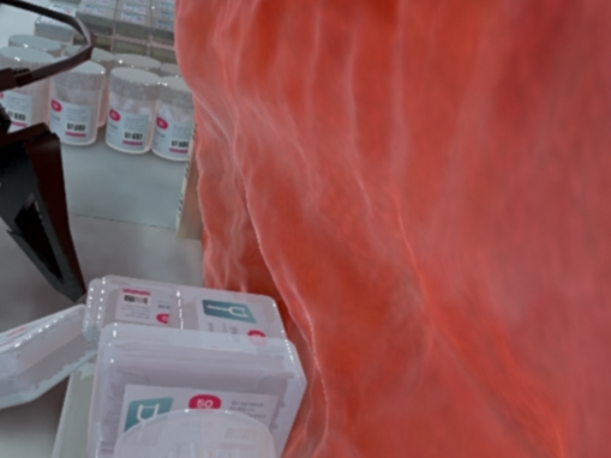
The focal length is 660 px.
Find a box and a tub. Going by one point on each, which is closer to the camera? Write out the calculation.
Box: at (136, 32), depth: about 99.4 cm
Tub: at (121, 121), depth: about 67.1 cm
Depths: 67.1 < 99.4
Closer to the camera: tub
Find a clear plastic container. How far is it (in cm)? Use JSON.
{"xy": [137, 447], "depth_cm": 19.7}
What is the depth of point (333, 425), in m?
0.218
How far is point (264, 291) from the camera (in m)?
0.377
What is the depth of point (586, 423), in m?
0.081
